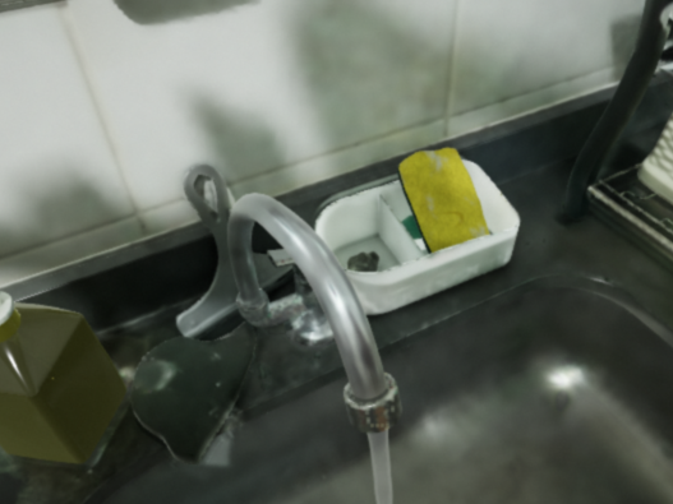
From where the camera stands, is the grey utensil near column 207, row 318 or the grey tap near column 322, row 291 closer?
the grey tap

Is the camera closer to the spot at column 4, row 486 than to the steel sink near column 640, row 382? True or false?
true

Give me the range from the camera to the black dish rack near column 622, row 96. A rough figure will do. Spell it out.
fifty-two centimetres

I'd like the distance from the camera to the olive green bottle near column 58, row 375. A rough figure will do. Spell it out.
thirty-nine centimetres

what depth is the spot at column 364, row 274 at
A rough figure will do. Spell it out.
forty-eight centimetres

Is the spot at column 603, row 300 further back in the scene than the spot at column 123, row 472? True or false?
true

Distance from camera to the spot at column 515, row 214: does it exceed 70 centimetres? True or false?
false

